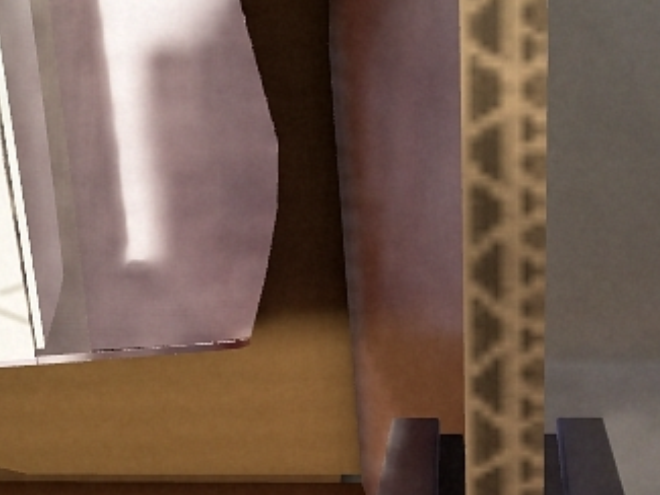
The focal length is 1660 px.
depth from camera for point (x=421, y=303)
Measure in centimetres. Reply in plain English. It's about 25.0 centimeters away.
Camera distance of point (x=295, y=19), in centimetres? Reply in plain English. Point (x=295, y=19) sits about 31.1 centimeters away.
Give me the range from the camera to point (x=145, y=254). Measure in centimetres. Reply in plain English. I'd estimate 32.5 centimeters.
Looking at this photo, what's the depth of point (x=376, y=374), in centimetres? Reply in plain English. The depth is 30.8 centimeters.
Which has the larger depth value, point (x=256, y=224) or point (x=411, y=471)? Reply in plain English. Point (x=256, y=224), by depth.
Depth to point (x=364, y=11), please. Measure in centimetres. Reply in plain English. Roughly 27.8 centimeters from the viewpoint.
